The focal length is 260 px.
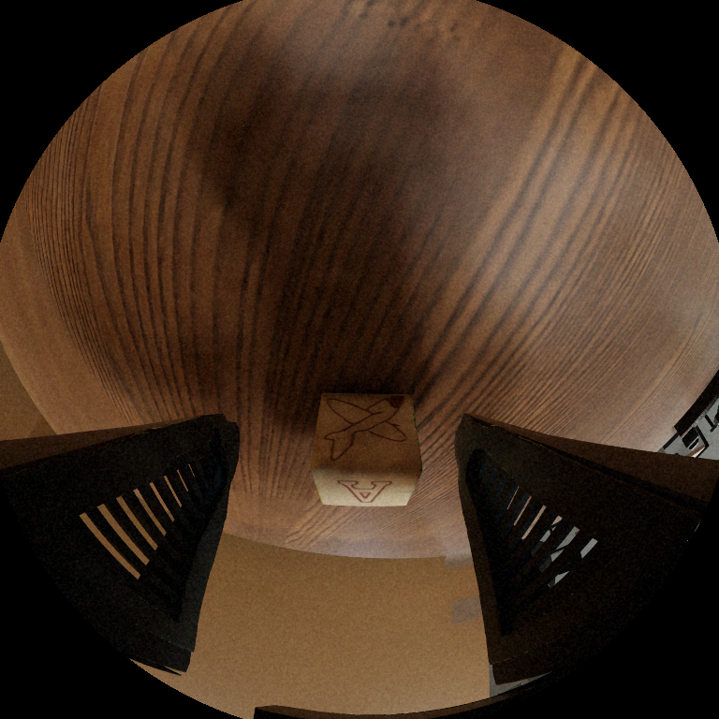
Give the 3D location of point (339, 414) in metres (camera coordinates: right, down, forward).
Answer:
(-0.006, 0.017, 0.079)

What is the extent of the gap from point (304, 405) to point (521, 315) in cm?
7.9

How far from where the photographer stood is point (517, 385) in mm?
85

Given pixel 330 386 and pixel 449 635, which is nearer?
pixel 330 386

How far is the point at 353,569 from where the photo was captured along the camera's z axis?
0.308 meters

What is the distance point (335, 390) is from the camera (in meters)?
0.087

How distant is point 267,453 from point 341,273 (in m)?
0.096

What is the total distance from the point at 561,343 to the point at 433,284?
0.054 metres

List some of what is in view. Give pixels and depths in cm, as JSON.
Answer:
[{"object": "cube", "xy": [351, 470], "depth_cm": 6.4}]

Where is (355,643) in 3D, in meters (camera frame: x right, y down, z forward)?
(-0.006, 0.403, 0.210)

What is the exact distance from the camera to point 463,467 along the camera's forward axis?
0.213 feet

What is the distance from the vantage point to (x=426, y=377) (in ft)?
0.272

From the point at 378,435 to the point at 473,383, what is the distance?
0.038 meters

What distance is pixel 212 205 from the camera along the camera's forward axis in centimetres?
4.9

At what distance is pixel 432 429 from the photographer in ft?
0.330

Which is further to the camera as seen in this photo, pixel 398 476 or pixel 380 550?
pixel 380 550

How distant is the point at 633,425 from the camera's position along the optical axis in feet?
0.371

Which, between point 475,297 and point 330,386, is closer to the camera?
point 475,297
